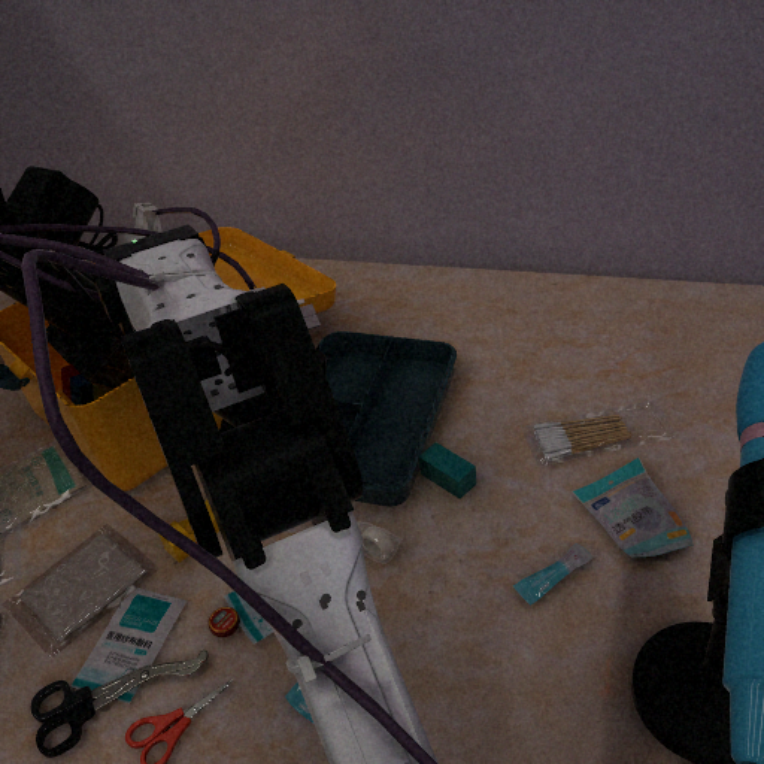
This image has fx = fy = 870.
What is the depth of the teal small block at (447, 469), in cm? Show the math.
True span ≈ 5.7 cm
Edge pixels: (422, 453), (473, 486)
Span in pixels = sqrt((473 - 422)^2 + (486 - 453)^2) = 61 px
Distance from the camera = focal length * true span / span in pixels = 870 * 5.7 / 61 = 81.3 cm
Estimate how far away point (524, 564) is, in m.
0.757
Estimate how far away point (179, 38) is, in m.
1.000
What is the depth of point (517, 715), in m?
0.658
